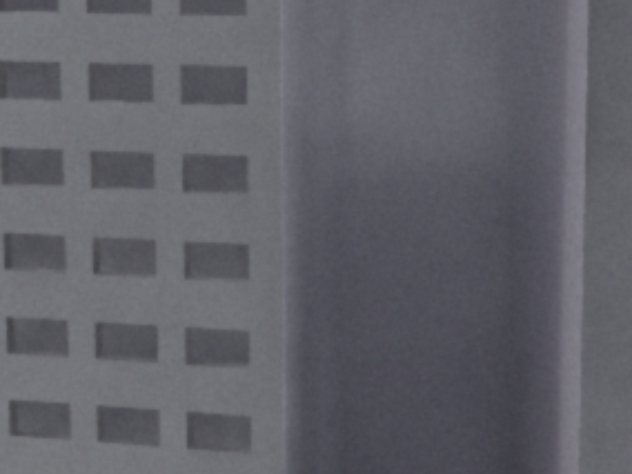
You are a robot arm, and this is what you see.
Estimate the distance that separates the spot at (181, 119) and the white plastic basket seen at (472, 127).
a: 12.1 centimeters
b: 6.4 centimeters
a
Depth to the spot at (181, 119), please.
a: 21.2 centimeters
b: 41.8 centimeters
a
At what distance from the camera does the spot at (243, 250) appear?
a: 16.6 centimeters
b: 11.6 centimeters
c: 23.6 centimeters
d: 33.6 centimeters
d
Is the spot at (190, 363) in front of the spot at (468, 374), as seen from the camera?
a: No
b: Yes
a
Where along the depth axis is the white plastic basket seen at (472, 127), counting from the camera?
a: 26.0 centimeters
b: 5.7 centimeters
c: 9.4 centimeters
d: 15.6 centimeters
c
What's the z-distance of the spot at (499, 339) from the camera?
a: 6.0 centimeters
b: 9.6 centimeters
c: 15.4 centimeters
b
